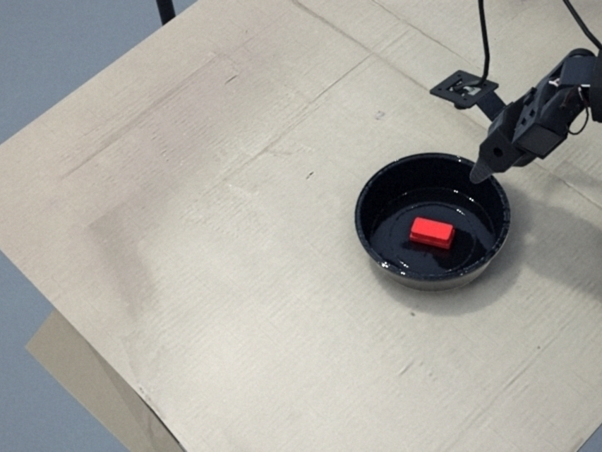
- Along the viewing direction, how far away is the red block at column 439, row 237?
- about 38.4 inches
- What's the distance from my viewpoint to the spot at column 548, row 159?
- about 40.7 inches
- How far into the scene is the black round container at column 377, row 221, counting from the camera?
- about 39.9 inches
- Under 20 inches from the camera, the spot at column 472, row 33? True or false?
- false
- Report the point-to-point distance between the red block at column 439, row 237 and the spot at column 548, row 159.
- about 6.0 inches
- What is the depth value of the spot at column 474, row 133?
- about 41.8 inches
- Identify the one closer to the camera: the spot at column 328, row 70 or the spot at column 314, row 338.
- the spot at column 314, row 338
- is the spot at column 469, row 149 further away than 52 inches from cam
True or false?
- false
